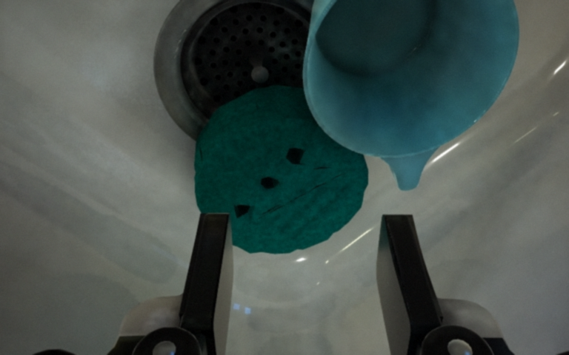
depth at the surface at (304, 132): 28.8 cm.
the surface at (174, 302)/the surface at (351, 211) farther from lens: The surface at (351, 211).
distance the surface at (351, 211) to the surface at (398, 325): 20.3 cm.
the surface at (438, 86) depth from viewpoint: 28.7 cm.
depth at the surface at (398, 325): 11.9 cm.
